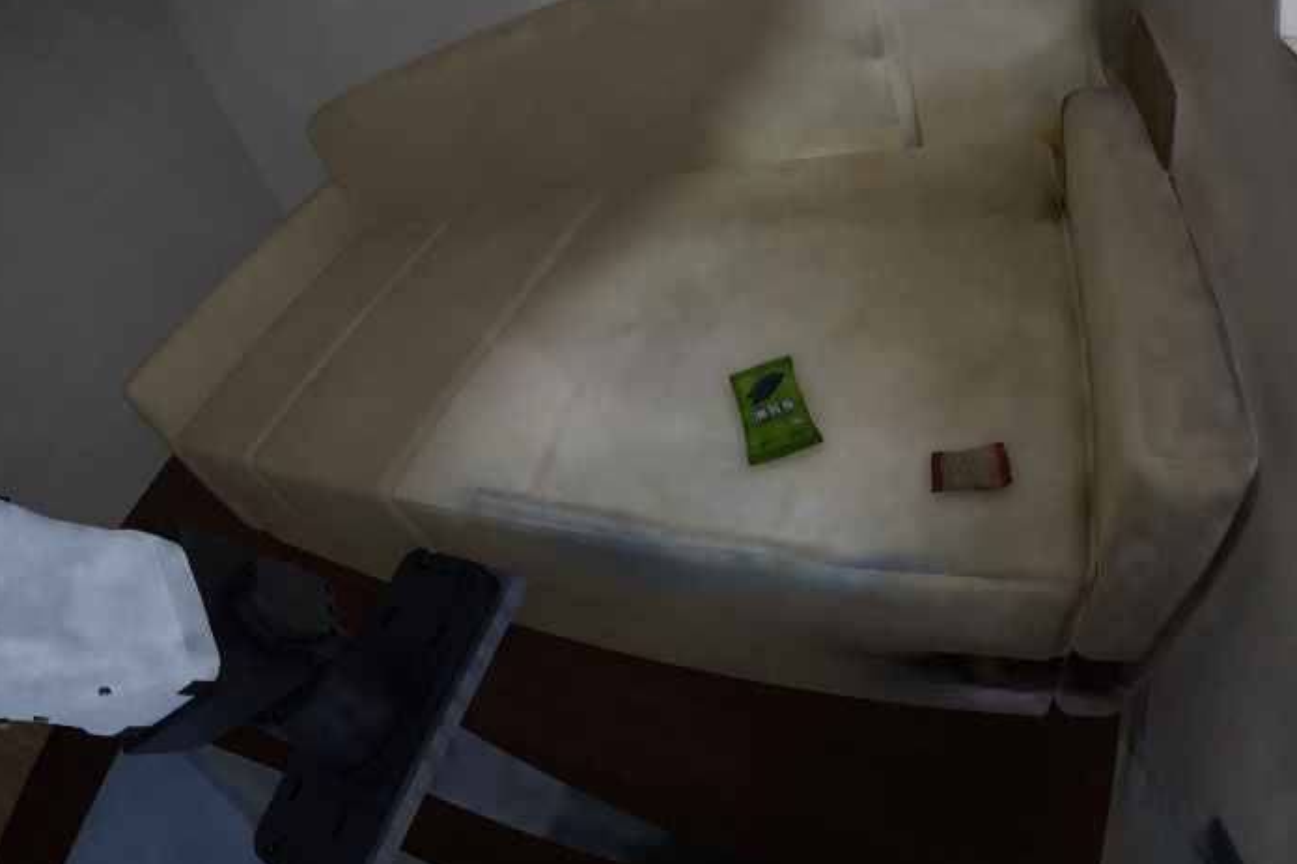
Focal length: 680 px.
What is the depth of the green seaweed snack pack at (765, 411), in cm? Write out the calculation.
True span ~ 7.1 cm
Edge pixels: (743, 420), (804, 398)
Apparent span = sqrt((804 - 743)**2 + (420 - 398)**2) = 65 px
Depth = focal length * true span / apparent span = 680 * 7.1 / 65 = 74.3 cm
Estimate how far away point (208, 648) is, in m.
0.16
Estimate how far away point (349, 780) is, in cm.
24.8
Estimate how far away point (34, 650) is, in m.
0.10
